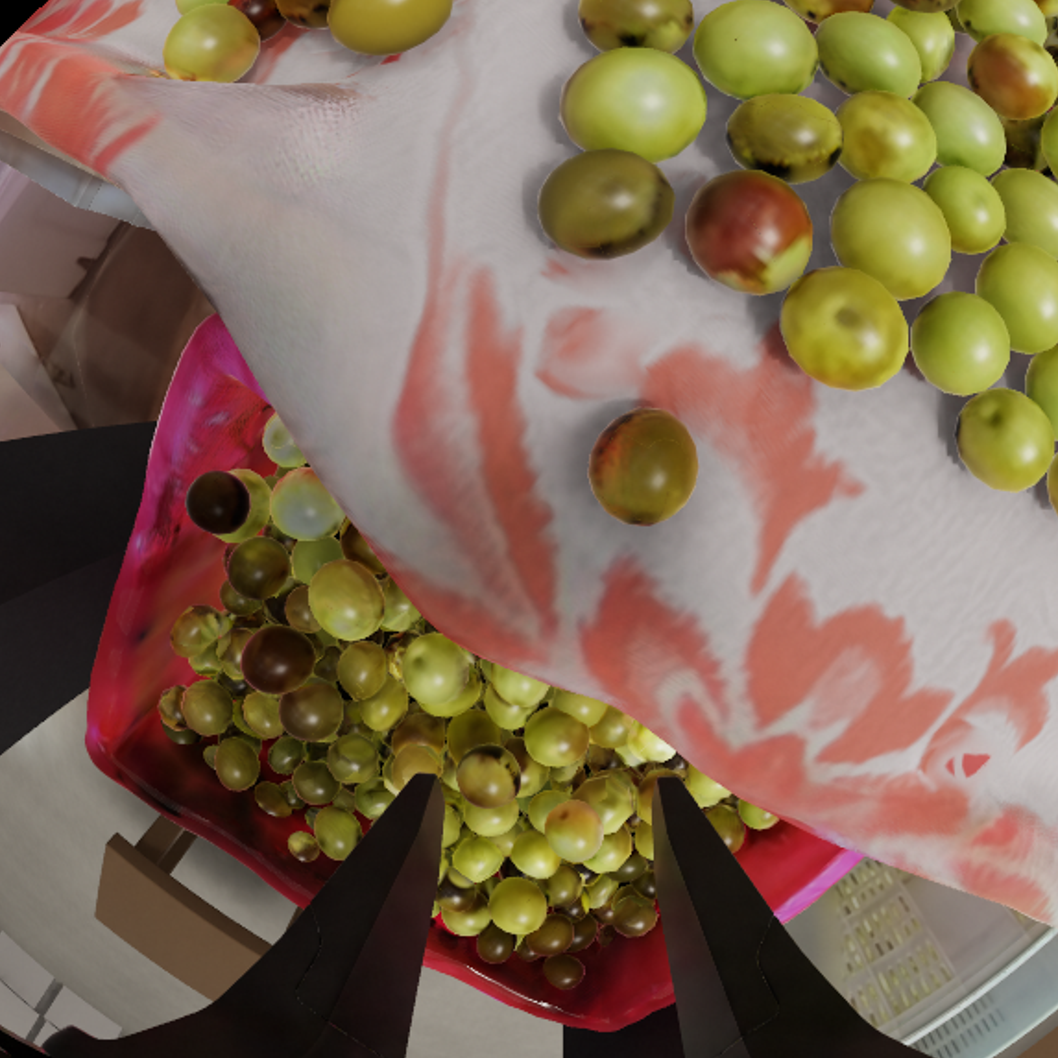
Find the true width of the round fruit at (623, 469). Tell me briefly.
27 millimeters wide.
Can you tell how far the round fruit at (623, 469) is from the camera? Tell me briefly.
Roughly 118 millimeters.
